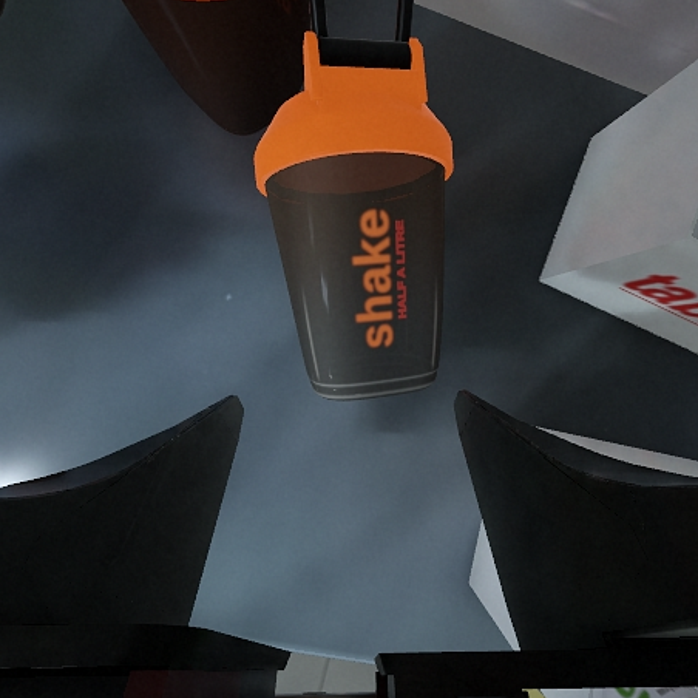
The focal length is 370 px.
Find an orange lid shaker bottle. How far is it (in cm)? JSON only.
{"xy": [363, 326], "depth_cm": 14.4}
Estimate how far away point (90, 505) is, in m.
0.070
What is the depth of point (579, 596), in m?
0.072
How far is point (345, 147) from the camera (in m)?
0.126
